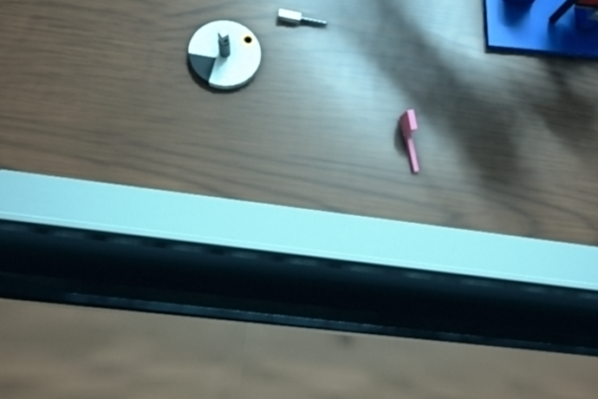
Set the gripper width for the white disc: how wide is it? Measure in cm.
Roughly 8.5 cm
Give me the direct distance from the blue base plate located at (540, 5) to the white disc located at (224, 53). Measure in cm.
Roughly 43.0 cm
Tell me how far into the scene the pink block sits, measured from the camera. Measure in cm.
Roughly 66.0 cm
